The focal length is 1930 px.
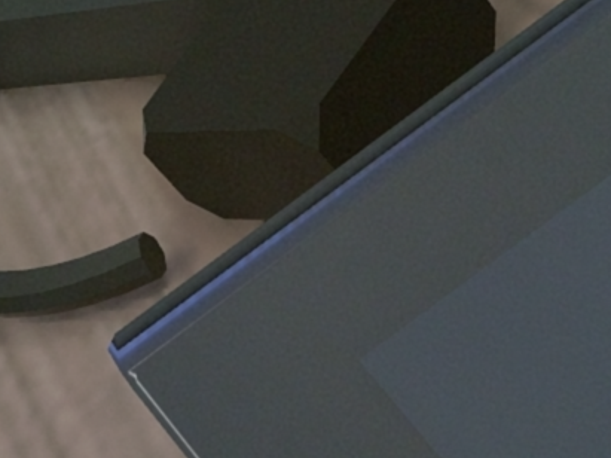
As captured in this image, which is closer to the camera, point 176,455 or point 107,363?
point 176,455

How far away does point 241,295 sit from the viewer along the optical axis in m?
0.128

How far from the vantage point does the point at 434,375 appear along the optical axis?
0.124 meters

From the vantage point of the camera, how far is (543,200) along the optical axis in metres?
0.125

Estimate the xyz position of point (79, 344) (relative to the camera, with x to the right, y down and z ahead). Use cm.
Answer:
(-3.7, 1.9, 31.8)

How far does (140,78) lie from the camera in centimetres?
36.1

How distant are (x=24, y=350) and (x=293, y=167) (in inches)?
2.53

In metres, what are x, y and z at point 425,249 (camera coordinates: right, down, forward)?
(0.008, 0.001, 0.126)

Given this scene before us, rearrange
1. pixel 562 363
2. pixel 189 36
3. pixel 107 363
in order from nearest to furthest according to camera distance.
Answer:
1. pixel 562 363
2. pixel 107 363
3. pixel 189 36

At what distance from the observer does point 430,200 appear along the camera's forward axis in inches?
4.99

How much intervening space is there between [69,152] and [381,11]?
91mm

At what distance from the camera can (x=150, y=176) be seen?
338mm

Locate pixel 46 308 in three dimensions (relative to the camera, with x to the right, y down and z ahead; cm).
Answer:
(-4.2, 1.3, 31.8)

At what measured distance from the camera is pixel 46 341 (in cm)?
32.3

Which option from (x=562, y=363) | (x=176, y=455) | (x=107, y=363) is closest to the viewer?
(x=562, y=363)

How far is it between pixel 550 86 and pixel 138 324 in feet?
0.106

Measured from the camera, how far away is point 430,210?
12.6 cm

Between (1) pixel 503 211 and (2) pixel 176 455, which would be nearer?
(1) pixel 503 211

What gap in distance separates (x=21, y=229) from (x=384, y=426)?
23.3 centimetres

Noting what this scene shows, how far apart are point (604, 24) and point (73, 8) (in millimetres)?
235

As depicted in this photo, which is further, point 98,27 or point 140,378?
point 98,27

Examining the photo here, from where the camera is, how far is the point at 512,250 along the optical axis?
124 millimetres

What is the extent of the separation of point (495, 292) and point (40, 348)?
0.681 feet
